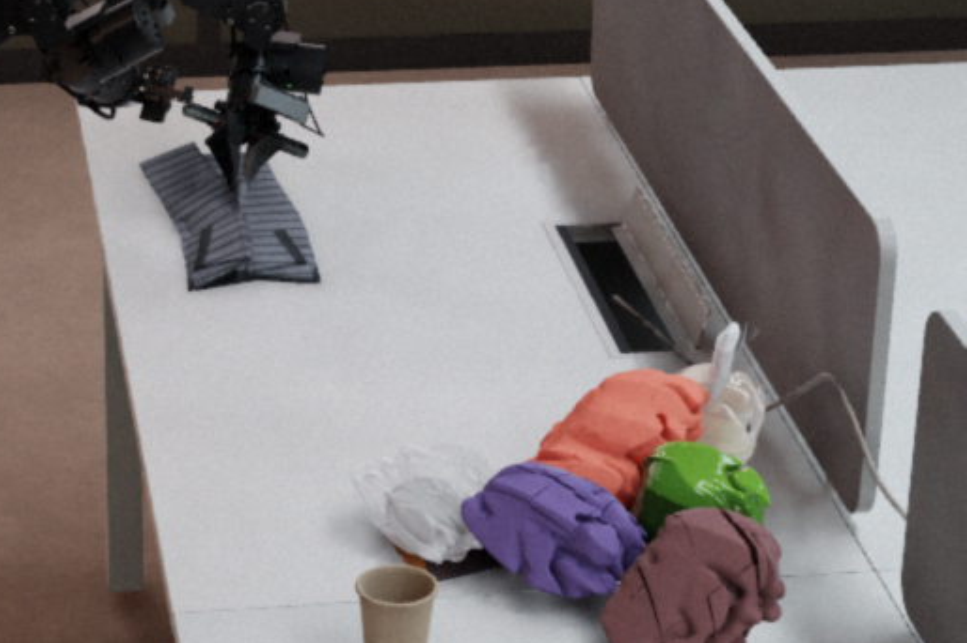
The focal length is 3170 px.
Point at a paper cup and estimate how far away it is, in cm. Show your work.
Position in the image: (403, 596)
Endpoints: (361, 608), (432, 608)
Span in pixels = 432 − 361 = 71 px
Real span ≈ 6.5 cm
Depth = focal length × real span / span in pixels = 3170 × 6.5 / 71 = 290.2 cm
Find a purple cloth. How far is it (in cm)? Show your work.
Position in the image: (557, 516)
Endpoints: (521, 573), (584, 478)
Span in pixels = √((584 − 521)² + (573 − 478)²) = 114 px
Real span ≈ 11.6 cm
Depth = focal length × real span / span in pixels = 3170 × 11.6 / 114 = 322.6 cm
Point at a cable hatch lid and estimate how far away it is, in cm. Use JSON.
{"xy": [685, 309], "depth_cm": 366.1}
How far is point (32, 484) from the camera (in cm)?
487.6
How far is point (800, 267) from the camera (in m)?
3.340
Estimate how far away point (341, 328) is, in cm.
364.3
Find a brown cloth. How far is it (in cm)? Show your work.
Position in the image: (683, 591)
Endpoints: (620, 580), (780, 580)
Span in pixels = 780 − 620 = 160 px
Real span ≈ 15.3 cm
Depth = focal length × real span / span in pixels = 3170 × 15.3 / 160 = 303.1 cm
